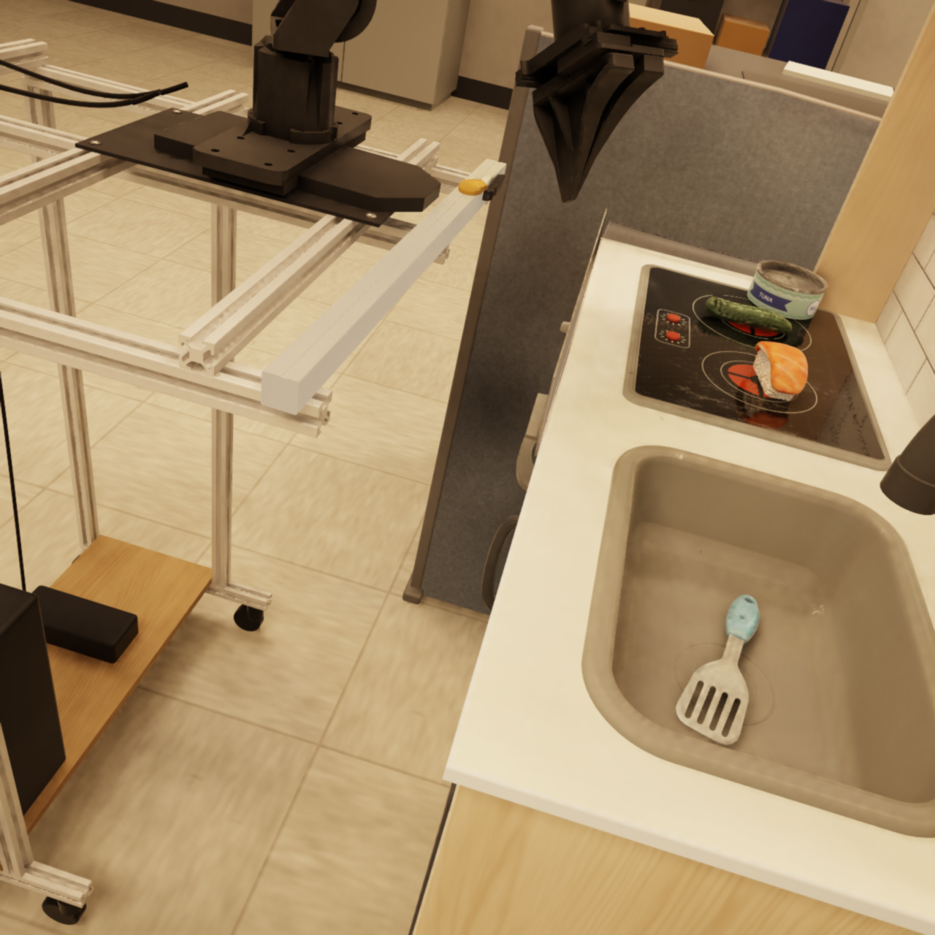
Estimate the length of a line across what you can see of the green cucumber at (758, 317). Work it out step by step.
Physical size ≈ 7.7 cm
Edges: (705, 305), (791, 326)
Size in the image = sqrt((791 - 705)^2 + (326 - 305)^2) = 89 px
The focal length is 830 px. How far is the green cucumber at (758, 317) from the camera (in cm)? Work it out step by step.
Depth = focal length * physical size / size in the image = 830 * 7.7 / 89 = 71.8 cm
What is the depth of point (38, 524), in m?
1.33
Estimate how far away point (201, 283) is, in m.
2.10
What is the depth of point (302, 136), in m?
0.63
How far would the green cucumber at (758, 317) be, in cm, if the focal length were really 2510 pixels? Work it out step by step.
Depth = focal length * physical size / size in the image = 2510 * 7.7 / 89 = 217.2 cm
